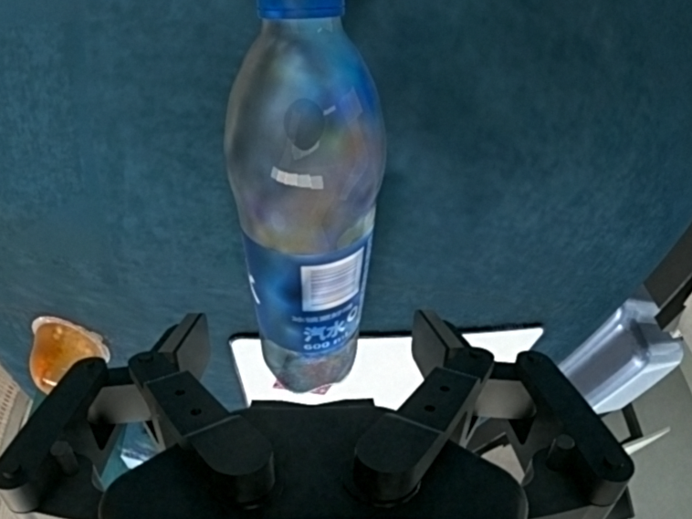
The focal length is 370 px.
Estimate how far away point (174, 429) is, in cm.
6.7
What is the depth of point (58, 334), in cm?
28.7
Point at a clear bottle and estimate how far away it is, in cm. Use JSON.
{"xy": [307, 97], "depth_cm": 10.7}
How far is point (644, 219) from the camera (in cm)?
20.3
